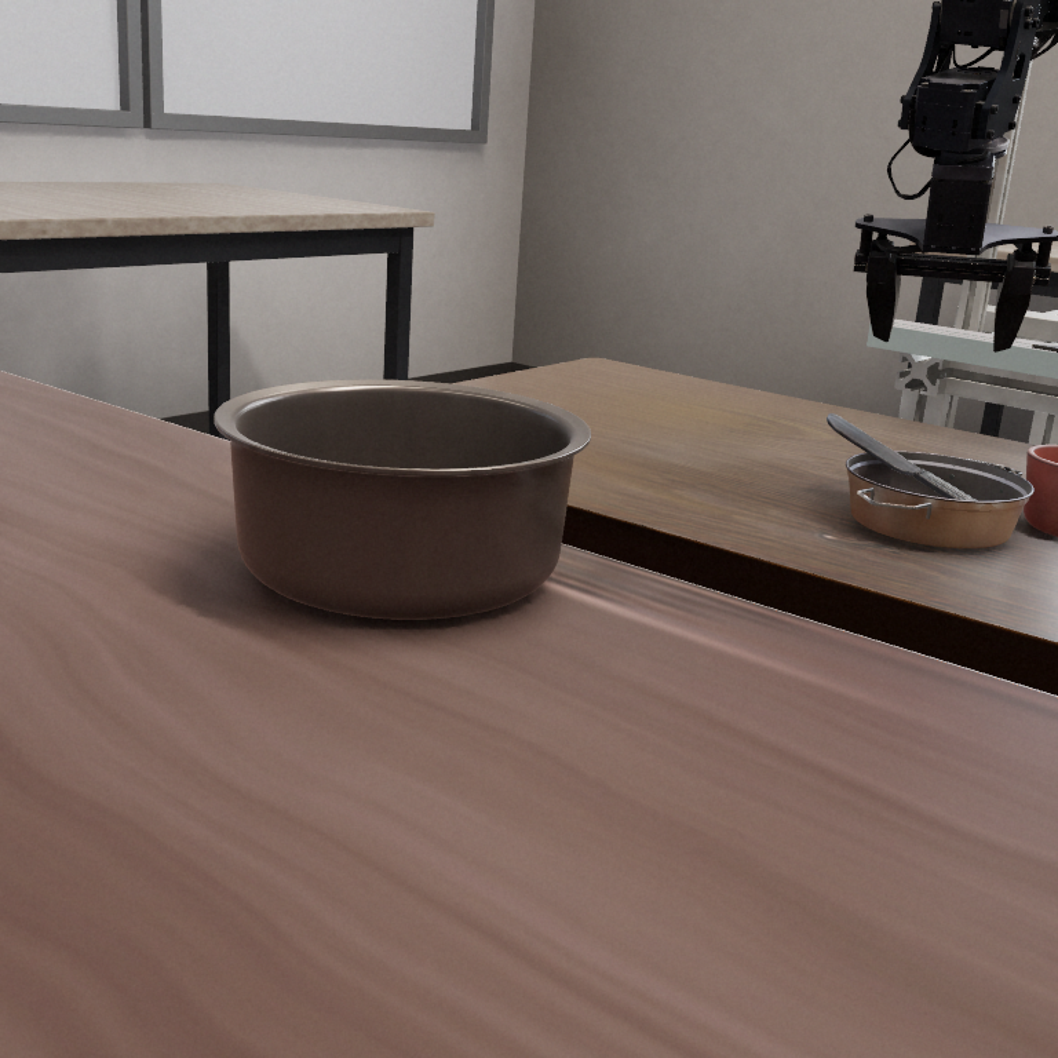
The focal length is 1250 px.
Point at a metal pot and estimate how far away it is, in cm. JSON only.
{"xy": [339, 493], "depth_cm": 38.1}
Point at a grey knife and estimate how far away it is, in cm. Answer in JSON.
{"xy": [850, 431], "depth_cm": 73.5}
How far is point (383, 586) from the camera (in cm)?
39.0
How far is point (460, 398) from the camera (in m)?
0.485
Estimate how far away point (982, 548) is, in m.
0.668
